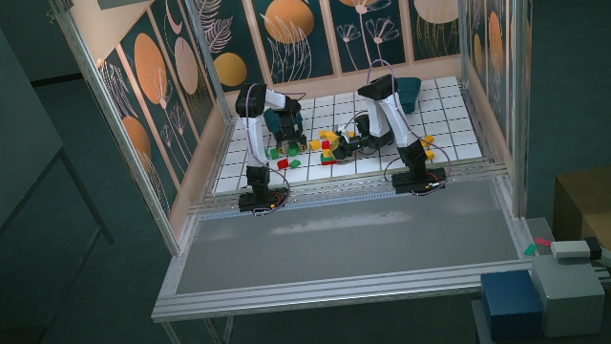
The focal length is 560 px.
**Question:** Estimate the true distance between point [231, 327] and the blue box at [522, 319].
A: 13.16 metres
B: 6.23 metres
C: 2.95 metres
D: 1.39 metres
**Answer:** D

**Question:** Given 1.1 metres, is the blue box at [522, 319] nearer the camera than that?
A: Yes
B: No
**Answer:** B

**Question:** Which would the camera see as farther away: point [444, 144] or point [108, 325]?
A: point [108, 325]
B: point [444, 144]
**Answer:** A

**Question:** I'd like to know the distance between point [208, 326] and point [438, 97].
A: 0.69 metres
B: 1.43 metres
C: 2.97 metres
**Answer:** B

